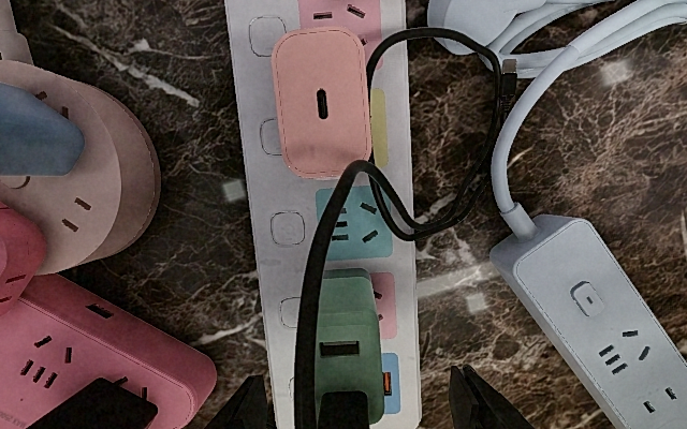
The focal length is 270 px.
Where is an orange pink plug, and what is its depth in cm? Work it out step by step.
Position in the image: (330, 62)
Edges: (314, 27), (331, 180)
Size in the image = sqrt((331 - 314)**2 + (180 - 27)**2) = 154 px
True size ~ 4.3 cm
Depth = focal length * true size / size in the image = 270 * 4.3 / 154 = 7.5 cm
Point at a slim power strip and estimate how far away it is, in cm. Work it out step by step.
Position in the image: (597, 313)
Edges: (556, 347), (635, 288)
Size in the image = sqrt((635 - 556)**2 + (347 - 288)**2) = 99 px
True size ~ 4.9 cm
Depth = focal length * true size / size in the image = 270 * 4.9 / 99 = 13.4 cm
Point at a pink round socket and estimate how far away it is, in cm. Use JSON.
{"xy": [76, 225], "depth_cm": 13.0}
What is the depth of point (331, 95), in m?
0.079
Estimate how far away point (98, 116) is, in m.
0.123
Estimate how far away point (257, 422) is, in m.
0.079
